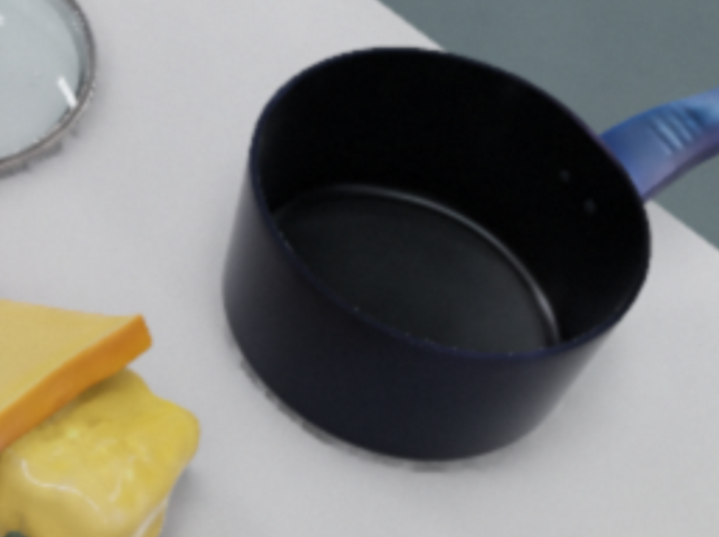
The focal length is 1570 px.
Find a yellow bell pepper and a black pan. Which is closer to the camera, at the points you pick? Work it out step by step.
Yellow bell pepper: pixel (82, 465), depth ≈ 55.0 cm
Black pan: pixel (435, 325), depth ≈ 71.4 cm
Comparison: 55.0 < 71.4
Answer: yellow bell pepper
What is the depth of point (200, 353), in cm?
67.4
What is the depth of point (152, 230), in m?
0.71
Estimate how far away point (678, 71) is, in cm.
210.7
